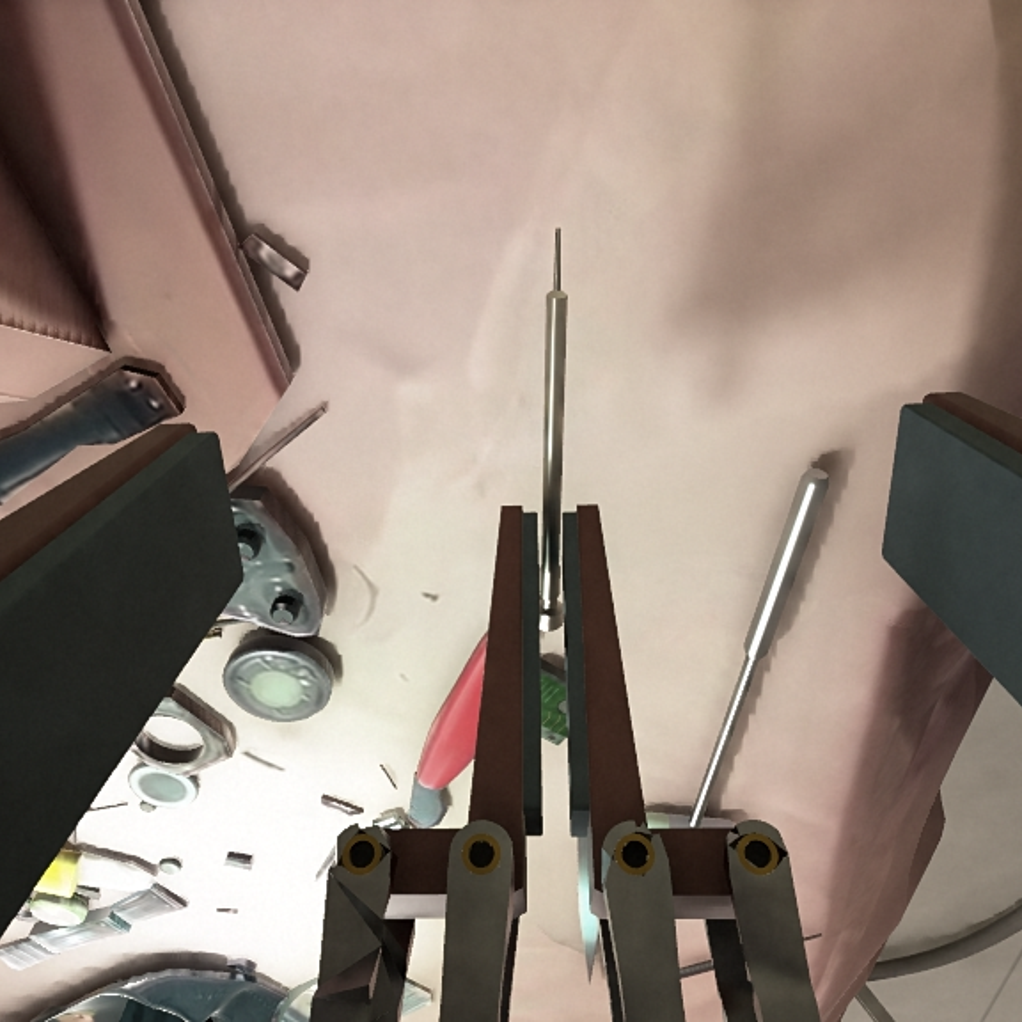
Q: Is the grey watch case near (297, 676) more than 6.7 cm wide, edge to edge?
A: Nope
Q: Tell which is farther away: the grey watch case near (297, 676) or the thin pin punch near (547, 613).
A: grey watch case
Q: Would you say the small hammer near (785, 566) or the watch case ring near (174, 762) is farther from the camera?
A: watch case ring
